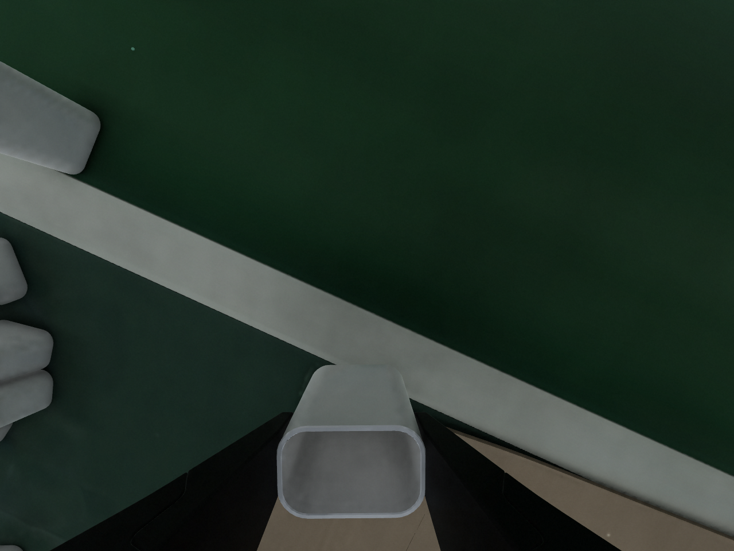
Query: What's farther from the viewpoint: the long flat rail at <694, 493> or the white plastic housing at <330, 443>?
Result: the long flat rail
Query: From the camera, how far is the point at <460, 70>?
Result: 14.4 centimeters
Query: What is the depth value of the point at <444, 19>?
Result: 14.3 centimeters
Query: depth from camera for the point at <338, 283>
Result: 15.1 centimeters
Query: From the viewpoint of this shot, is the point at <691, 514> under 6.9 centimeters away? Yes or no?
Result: no
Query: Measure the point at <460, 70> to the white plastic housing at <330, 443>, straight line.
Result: 21.1 centimeters
